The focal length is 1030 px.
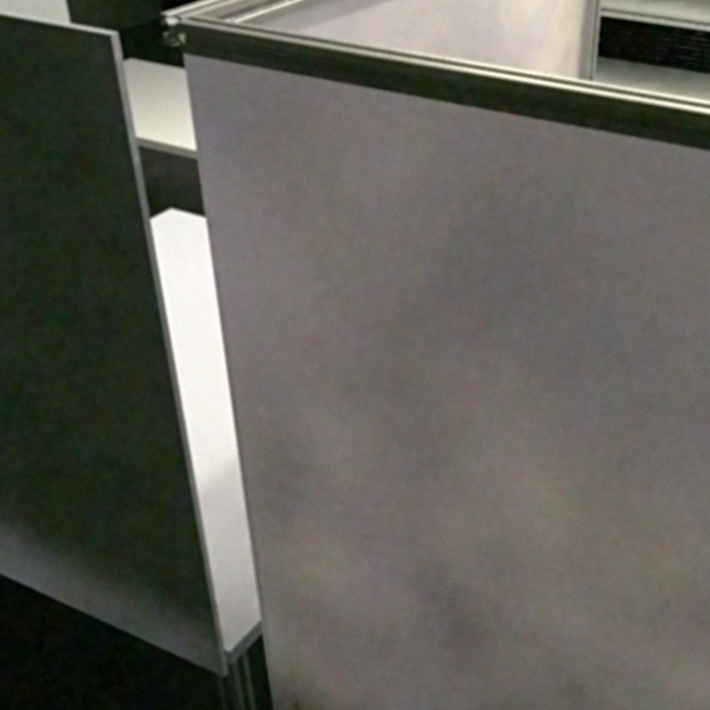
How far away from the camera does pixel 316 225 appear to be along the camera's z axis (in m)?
1.104

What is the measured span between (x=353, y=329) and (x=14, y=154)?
0.479 m

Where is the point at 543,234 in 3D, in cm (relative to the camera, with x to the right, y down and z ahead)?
(17.4, -11.1, 95.7)

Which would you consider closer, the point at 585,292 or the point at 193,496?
the point at 585,292

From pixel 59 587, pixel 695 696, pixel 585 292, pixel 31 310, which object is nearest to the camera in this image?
pixel 585 292

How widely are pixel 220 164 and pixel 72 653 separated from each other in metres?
1.872

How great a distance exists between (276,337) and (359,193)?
233mm

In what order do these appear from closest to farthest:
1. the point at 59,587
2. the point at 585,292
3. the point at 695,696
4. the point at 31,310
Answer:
the point at 585,292 < the point at 695,696 < the point at 31,310 < the point at 59,587

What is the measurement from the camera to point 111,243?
1284 mm

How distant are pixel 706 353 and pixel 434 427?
0.332 m

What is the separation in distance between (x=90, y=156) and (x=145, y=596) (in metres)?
0.723

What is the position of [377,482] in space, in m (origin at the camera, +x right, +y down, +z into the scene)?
(0.028, 0.153, 1.231)

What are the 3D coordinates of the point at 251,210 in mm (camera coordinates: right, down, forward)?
(-108, -152, 1145)

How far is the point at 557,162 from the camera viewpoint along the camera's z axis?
91.7 cm

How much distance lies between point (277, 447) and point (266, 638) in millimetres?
372

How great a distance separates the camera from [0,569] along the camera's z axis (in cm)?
185.6

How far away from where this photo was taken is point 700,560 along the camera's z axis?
40.12 inches

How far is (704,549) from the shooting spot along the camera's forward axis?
101.0 cm

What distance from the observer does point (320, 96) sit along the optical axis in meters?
1.029

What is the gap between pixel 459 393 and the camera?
109.8cm

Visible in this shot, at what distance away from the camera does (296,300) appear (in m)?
1.168

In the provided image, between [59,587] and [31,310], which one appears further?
[59,587]

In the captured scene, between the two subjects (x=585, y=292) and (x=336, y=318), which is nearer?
(x=585, y=292)
